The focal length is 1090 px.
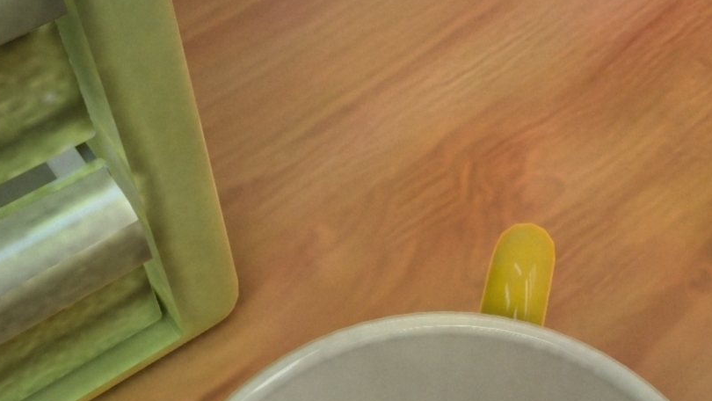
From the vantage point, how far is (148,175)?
0.205 m

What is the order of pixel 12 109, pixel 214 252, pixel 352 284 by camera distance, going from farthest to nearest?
pixel 352 284 → pixel 214 252 → pixel 12 109

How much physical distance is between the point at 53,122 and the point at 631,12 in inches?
7.54

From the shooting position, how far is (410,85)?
1.005ft

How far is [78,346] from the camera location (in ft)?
0.790

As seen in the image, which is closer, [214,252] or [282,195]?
[214,252]

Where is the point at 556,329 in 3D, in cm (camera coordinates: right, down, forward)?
(4.8, 3.1, 26.0)

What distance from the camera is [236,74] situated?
1.020ft

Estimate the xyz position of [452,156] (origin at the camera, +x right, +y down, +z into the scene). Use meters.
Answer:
(0.026, -0.012, 0.291)

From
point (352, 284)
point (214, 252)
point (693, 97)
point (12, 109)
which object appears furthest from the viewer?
point (693, 97)

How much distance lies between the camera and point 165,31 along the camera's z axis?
0.184 meters

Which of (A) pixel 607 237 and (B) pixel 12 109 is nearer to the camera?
(B) pixel 12 109

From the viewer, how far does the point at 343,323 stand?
0.864 feet

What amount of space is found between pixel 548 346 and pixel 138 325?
126 millimetres

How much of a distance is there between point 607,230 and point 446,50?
0.244 feet

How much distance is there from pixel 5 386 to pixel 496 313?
12.2 centimetres

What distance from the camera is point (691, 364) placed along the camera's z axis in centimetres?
25.3

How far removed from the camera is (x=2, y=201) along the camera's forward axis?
272mm

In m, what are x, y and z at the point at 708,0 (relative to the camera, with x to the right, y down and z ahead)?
(0.107, -0.060, 0.322)

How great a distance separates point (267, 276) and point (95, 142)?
0.066 metres

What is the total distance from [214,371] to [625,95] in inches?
5.36

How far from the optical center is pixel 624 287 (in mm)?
266

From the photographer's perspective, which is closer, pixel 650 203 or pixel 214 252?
pixel 214 252
